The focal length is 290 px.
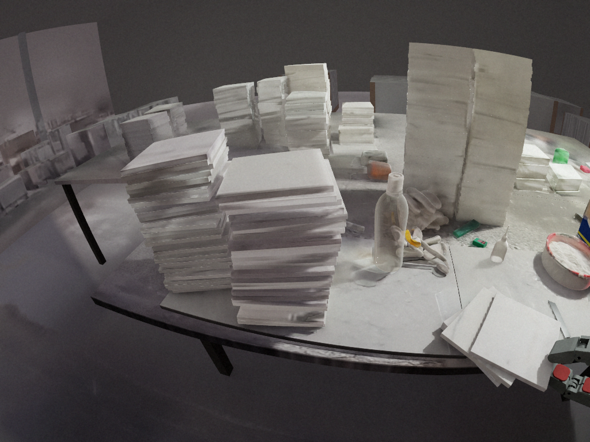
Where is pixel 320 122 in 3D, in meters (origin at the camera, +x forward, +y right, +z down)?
(1.090, 0.101, -0.387)

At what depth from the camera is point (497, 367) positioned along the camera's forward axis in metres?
0.320

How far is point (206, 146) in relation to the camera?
438 millimetres

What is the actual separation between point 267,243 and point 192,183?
0.159 metres

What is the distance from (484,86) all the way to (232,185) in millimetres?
604

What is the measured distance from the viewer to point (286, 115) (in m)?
1.162

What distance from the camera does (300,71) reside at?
124.1cm

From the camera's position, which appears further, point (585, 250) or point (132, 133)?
point (132, 133)

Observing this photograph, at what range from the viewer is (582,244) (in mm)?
480

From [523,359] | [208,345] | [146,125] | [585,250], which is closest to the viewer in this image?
[523,359]

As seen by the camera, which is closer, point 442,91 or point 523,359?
point 523,359

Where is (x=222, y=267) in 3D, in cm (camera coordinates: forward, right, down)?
(53.5, -13.9, 8.9)

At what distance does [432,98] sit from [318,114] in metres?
0.592

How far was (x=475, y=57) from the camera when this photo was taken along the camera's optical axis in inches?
19.56

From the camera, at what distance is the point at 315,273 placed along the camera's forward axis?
40.5 centimetres

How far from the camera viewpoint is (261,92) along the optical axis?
1.290 metres

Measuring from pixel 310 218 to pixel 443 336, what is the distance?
29.2 centimetres
